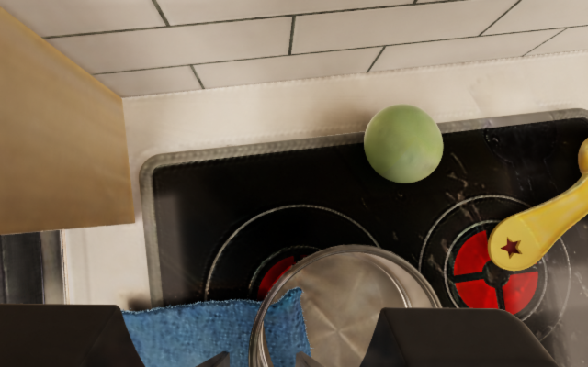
the green ball offset left or right of the jaws = Right by 61 millimeters.
end-effector offset to the yellow dish brush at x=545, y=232 = Right by 159 millimeters; up by 17 millimeters; forward by 66 millimeters.
the spot at x=72, y=267 L-R distance from jaws = Left by 109 millimeters.
